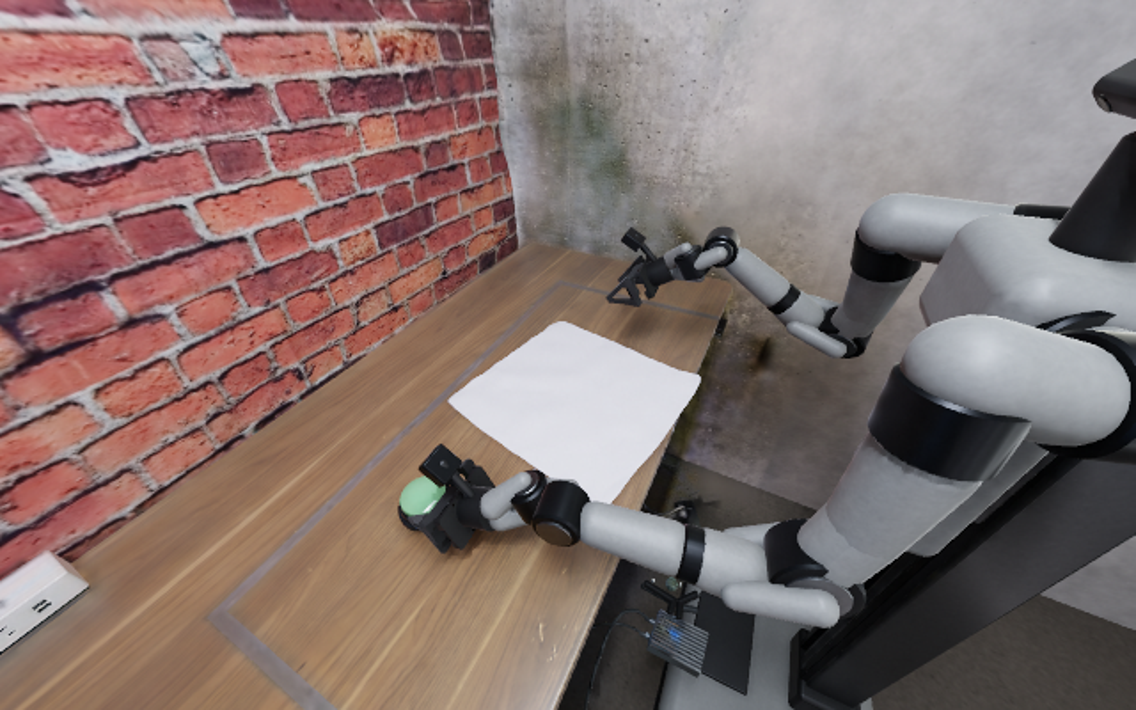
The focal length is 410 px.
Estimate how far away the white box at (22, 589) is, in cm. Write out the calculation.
Real span ~ 8.4 cm
Endpoints: (10, 573), (46, 620)
Apparent span = sqrt((46 - 10)**2 + (620 - 573)**2) = 59 px
Depth = focal length * real span / apparent span = 410 * 8.4 / 59 = 58.4 cm
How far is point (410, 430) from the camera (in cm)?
82.1
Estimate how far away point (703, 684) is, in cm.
103.3
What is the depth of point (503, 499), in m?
0.549
